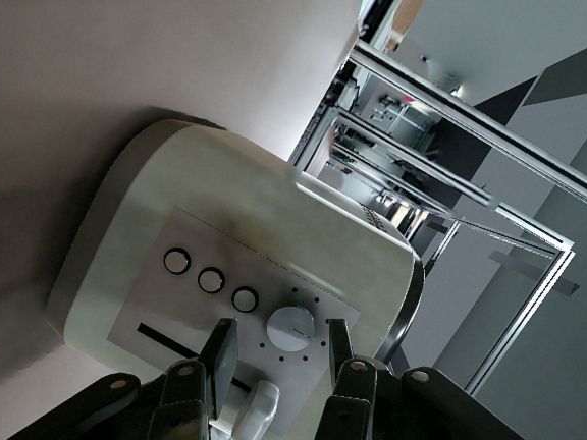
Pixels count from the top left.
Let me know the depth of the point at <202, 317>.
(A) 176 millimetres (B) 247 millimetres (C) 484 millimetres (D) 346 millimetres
A
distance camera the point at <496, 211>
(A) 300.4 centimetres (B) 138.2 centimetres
B
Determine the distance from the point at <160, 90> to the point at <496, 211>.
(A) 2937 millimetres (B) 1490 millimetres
B
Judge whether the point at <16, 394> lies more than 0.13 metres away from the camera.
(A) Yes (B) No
A
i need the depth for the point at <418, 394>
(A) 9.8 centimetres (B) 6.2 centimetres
A
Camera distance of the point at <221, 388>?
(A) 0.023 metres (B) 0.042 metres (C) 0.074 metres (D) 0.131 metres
D
